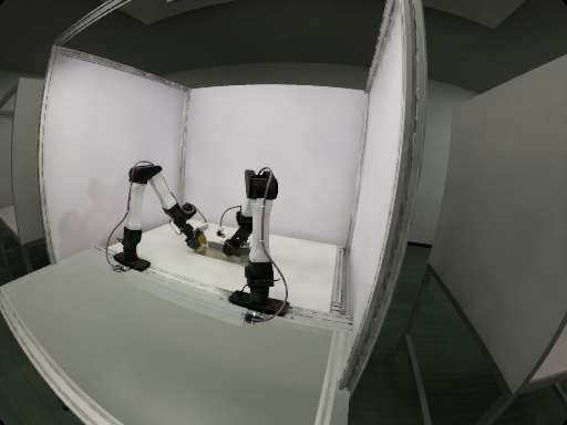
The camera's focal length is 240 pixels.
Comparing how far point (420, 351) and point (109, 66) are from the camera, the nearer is point (109, 66).
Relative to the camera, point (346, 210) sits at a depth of 1.43 metres.
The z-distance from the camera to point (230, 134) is 1.51 metres.
